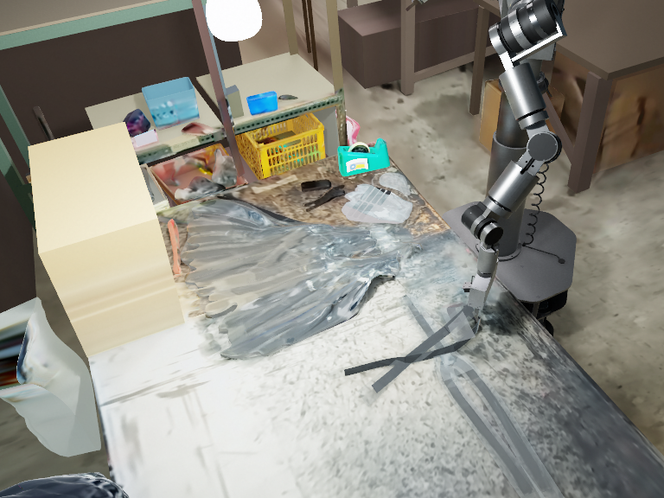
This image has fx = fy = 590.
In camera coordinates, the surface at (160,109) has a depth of 211 cm.
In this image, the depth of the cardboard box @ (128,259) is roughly 160 cm.
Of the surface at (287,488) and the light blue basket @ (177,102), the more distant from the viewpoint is the light blue basket @ (177,102).
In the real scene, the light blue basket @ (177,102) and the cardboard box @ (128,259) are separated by 76 cm, point to point.
